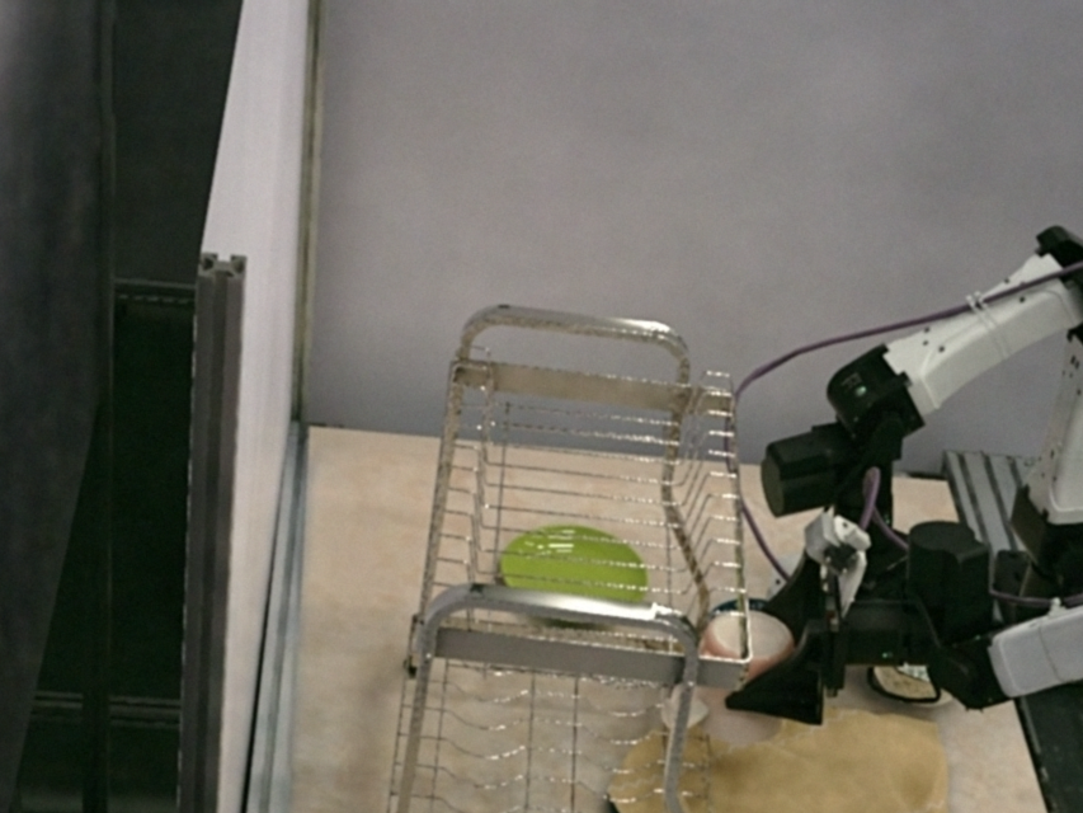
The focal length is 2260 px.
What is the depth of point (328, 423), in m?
2.55
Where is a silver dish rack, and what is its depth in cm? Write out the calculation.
Position in the image: (502, 649)
Edge pixels: (409, 635), (745, 680)
Apparent span = √((745 - 409)² + (680 - 635)²) = 339 px
Real span ≈ 25.2 cm
Distance = focal length · real span / apparent span = 2260 · 25.2 / 339 = 168.0 cm
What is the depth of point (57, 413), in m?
2.10
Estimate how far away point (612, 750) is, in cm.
212.4
